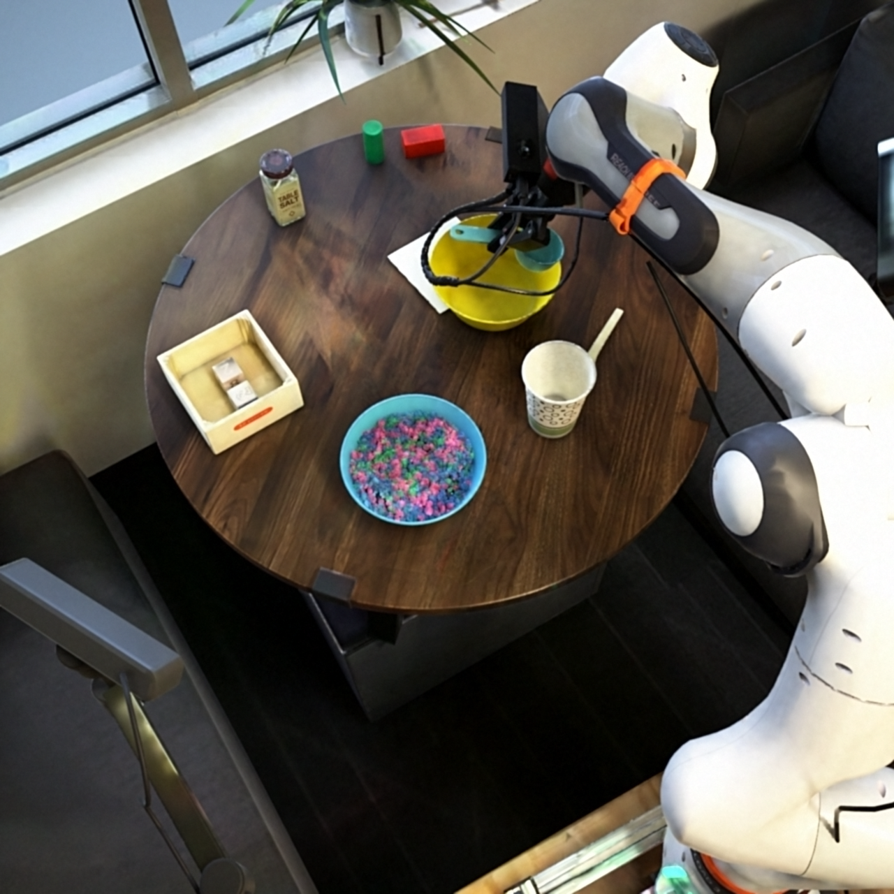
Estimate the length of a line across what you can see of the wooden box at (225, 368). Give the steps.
Real size ≈ 14.5 cm
Opposite edges: (204, 331), (260, 429)
Size in the image = √((260 − 204)² + (429 − 331)²) = 113 px
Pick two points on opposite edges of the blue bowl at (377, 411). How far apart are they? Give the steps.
Real size ≈ 17.5 cm
Opposite edges: (340, 459), (485, 459)
Size in the image = 485 − 340 = 145 px
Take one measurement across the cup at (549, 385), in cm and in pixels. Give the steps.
Real size ≈ 8.4 cm
Opposite edges: (522, 372), (583, 402)
Size in the image = √((583 − 522)² + (402 − 372)²) = 68 px
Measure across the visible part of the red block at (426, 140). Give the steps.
Real size ≈ 6.5 cm
Opposite edges: (402, 145), (444, 137)
Size in the image = √((444 − 402)² + (145 − 137)²) = 43 px
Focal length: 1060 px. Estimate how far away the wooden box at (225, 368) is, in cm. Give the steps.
Distance from the camera = focal length × real size / size in the image = 1060 × 14.5 / 113 = 136.0 cm
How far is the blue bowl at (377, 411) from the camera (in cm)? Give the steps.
Distance from the camera = focal length × real size / size in the image = 1060 × 17.5 / 145 = 127.9 cm
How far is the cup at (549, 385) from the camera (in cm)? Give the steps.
Distance from the camera = focal length × real size / size in the image = 1060 × 8.4 / 68 = 130.9 cm
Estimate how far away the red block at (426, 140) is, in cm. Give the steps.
Distance from the camera = focal length × real size / size in the image = 1060 × 6.5 / 43 = 160.2 cm
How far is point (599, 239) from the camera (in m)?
1.493
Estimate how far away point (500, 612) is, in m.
1.972
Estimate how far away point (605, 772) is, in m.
2.168
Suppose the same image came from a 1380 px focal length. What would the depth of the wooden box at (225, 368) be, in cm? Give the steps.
Distance from the camera = focal length × real size / size in the image = 1380 × 14.5 / 113 = 177.1 cm
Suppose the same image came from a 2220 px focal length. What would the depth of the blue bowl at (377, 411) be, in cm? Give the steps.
Distance from the camera = focal length × real size / size in the image = 2220 × 17.5 / 145 = 267.9 cm
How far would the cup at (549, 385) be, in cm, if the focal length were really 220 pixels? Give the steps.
Distance from the camera = focal length × real size / size in the image = 220 × 8.4 / 68 = 27.2 cm
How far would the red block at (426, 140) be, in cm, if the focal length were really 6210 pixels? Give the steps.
Distance from the camera = focal length × real size / size in the image = 6210 × 6.5 / 43 = 938.7 cm
